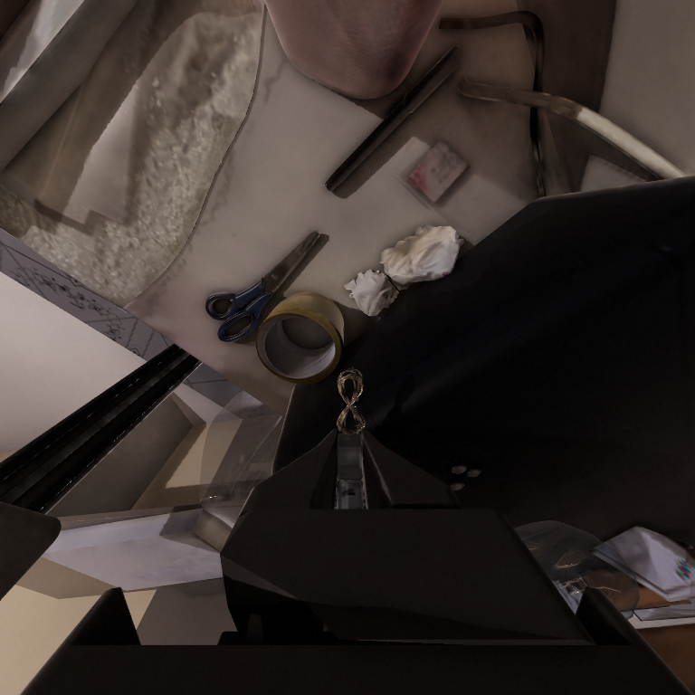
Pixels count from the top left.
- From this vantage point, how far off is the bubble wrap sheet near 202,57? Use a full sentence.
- The distance between the lens and the bubble wrap sheet near 202,57 is 166 mm.
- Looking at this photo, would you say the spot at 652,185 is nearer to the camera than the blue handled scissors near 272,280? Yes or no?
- yes
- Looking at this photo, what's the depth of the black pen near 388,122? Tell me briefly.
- The depth at the black pen near 388,122 is 186 mm.
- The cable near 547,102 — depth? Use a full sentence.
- Seen from the camera, the cable near 547,102 lies at a depth of 164 mm.
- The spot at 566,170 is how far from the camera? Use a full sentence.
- From the lens, the spot at 566,170 is about 211 mm away.
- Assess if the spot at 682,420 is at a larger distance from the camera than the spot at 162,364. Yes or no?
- no
